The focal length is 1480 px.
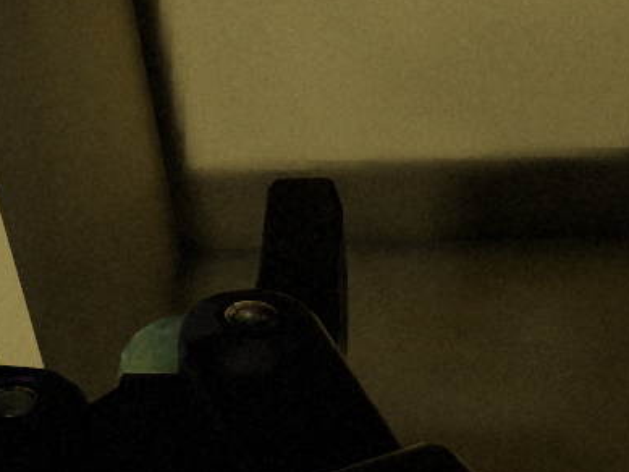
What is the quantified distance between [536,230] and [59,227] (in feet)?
0.736

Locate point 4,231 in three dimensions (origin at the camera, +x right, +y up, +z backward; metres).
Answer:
(-0.074, 0.001, -0.353)

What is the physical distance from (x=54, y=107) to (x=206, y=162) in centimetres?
15.4

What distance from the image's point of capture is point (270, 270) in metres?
0.139

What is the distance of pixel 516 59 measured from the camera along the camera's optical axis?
516 millimetres

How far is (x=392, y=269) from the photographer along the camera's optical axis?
1.839ft

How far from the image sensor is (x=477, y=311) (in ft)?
1.770

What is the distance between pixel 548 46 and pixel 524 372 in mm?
113

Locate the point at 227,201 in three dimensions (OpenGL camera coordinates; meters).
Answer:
(-0.033, 0.013, -0.562)

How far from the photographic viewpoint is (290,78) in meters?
0.525

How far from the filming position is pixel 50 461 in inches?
4.32

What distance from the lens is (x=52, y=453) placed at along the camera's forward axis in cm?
11.0

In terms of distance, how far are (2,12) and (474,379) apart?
0.229m

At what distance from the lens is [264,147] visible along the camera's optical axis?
0.545m

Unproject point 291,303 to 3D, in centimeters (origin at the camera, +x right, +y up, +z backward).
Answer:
(-0.2, -0.6, -12.4)

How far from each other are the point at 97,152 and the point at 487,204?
17.1 centimetres

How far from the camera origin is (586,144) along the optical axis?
0.538m
